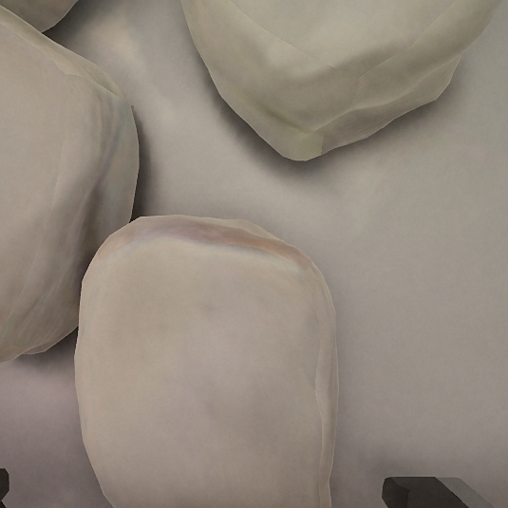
Q1. Please report the left/right offset of the white rounded block located at [251, 338] from the gripper. Reply in plain English.
A1. Just about 12 mm to the right.

Q2. Please report the left/right offset of pixel [118, 360] from the gripper. Reply in plain English.
A2. Just about 20 mm to the left.

Q3. Please report the left/right offset of pixel [316, 54] from the gripper. Reply in plain English.
A3. Just about 26 mm to the right.

Q4. Please report the left/right offset of pixel [57, 151] from the gripper. Reply in plain English.
A4. Just about 33 mm to the left.

Q5. by how far is the white rounded block located at [251, 338] above or below the gripper axis in the wrist cam image
Reply in plain English.
A5. Should be 32 mm up.

Q6. how far forward must the claw go to be level with the white rounded block located at [251, 338]
Reply in plain English.
A6. 15 mm more.

